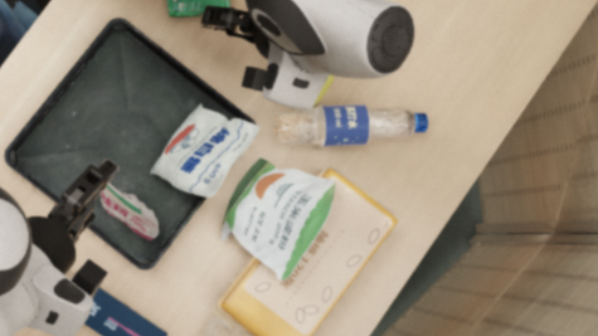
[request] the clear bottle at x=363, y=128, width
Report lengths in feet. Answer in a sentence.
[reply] A grasp on the clear bottle at x=363, y=128 requires a jaw opening of about 0.2 feet.
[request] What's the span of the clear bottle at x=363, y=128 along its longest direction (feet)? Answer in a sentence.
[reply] Measured along its longest side, the clear bottle at x=363, y=128 is about 0.7 feet.
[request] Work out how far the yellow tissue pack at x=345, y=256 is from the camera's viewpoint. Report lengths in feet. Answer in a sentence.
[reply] In camera coordinates, the yellow tissue pack at x=345, y=256 has a depth of 4.0 feet.
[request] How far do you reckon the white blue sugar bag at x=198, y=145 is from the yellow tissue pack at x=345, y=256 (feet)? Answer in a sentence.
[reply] As the crow flies, the white blue sugar bag at x=198, y=145 to the yellow tissue pack at x=345, y=256 is 0.9 feet.
